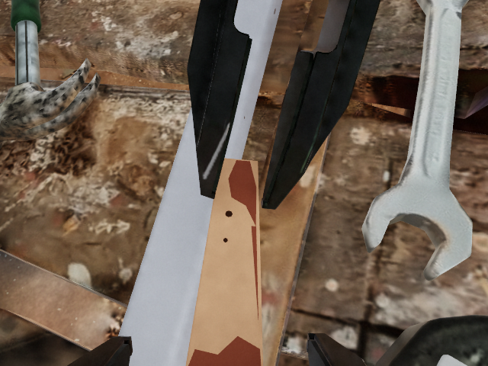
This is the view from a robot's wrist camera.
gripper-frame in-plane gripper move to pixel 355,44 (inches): right 1, up 3
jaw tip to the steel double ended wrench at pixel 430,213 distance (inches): 6
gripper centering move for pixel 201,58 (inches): left 0, up 3
